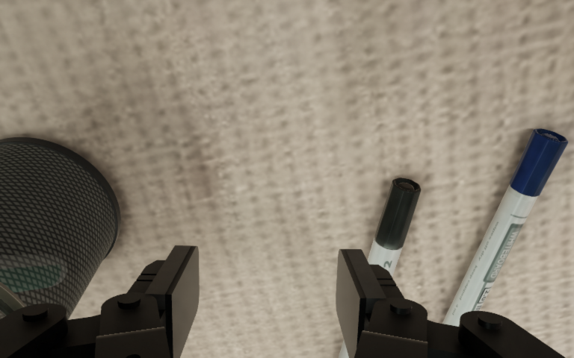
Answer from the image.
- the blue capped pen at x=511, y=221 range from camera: 24.7 centimeters.
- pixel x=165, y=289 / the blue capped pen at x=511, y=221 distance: 19.2 centimeters.
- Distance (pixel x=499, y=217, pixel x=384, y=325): 17.2 centimeters.
